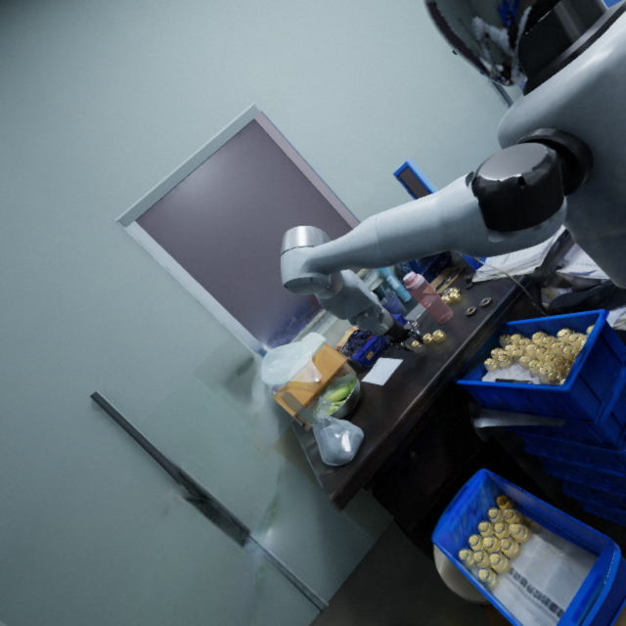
the blue tray at (608, 600) depth	0.6 m
sensor-to-plastic bag at (292, 363) distance	1.4 m
shallower of the blue stacked crate at (558, 467) and the spot at pixel (121, 619)	the blue stacked crate at (558, 467)
camera range to the spot at pixel (577, 552)	0.8 m
